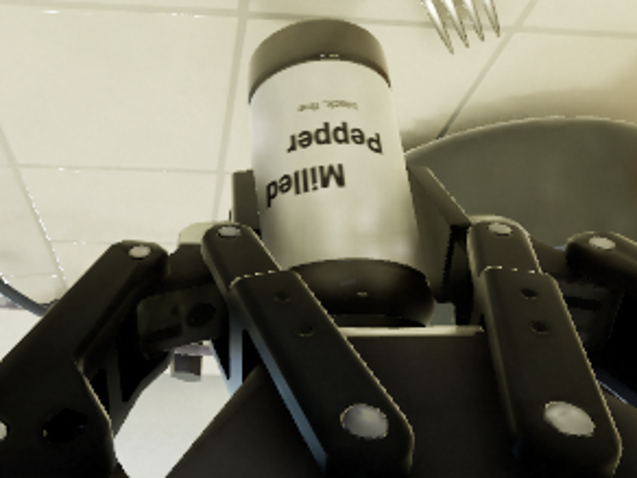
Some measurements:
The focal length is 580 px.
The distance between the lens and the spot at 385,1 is 21.3cm.
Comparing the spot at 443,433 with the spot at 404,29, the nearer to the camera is the spot at 443,433.
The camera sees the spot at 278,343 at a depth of 8.7cm.
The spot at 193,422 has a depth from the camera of 72.1cm.
